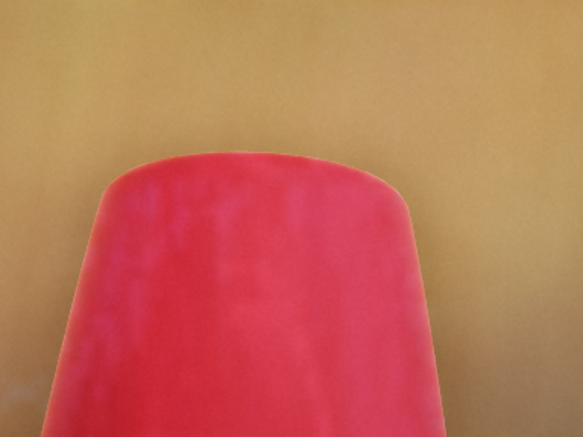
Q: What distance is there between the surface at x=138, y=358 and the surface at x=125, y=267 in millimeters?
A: ~14mm
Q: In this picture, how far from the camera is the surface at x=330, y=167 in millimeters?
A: ~103mm
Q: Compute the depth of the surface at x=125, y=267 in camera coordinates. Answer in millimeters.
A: ~99mm
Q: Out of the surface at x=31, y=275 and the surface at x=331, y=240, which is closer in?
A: the surface at x=331, y=240
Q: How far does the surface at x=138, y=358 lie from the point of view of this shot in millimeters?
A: ~91mm
